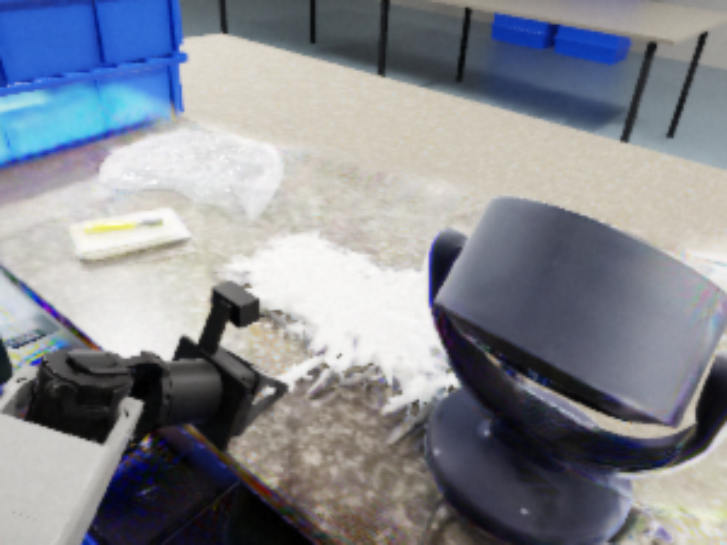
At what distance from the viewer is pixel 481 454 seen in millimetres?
554

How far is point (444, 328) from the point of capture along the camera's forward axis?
578 millimetres

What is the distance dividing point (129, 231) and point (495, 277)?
2.124ft

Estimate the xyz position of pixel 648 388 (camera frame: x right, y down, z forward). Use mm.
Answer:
(190, 77, 393)

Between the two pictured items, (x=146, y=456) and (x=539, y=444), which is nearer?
(x=539, y=444)

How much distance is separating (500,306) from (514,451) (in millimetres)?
202

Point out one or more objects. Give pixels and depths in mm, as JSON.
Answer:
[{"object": "desk fan", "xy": [536, 289], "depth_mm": 406}]

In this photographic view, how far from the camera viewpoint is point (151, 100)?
127.9 centimetres

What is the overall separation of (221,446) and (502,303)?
0.288 meters

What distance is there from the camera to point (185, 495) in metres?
1.389

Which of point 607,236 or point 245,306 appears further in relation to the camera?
point 245,306

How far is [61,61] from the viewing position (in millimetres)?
1096

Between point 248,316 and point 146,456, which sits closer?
point 248,316

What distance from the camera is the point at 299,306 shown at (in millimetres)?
756

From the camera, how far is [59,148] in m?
1.171

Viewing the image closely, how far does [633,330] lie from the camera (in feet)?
1.273

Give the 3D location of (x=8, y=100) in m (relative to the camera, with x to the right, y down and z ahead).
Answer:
(-0.623, -0.304, 1.059)

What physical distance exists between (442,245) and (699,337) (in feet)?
0.714
